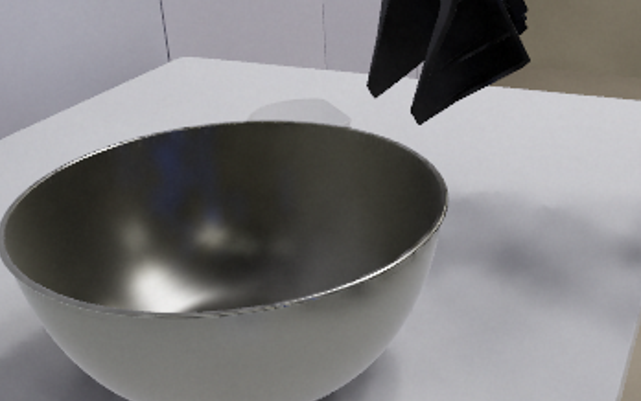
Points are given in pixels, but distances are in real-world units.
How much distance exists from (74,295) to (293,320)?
0.555 feet

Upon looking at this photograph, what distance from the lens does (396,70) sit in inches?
23.68

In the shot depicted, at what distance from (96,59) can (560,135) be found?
20.33 inches

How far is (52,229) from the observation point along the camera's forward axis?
1.448ft

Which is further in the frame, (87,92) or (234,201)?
(87,92)

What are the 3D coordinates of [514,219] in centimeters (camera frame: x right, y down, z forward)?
(13.6, 1.4, 56.9)

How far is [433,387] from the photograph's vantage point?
16.08 inches

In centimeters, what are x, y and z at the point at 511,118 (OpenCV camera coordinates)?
(17.5, -7.5, 75.2)

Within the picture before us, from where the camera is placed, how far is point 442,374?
417 mm

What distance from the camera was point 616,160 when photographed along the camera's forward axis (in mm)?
652

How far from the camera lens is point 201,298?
49.1cm

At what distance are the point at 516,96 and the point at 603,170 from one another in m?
0.189

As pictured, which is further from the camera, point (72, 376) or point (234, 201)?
point (234, 201)

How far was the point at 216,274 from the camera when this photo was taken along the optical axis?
0.502 metres

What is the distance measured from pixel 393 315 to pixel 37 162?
0.454 m

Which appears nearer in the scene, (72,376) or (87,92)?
(72,376)

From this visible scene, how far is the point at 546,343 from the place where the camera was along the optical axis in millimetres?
436
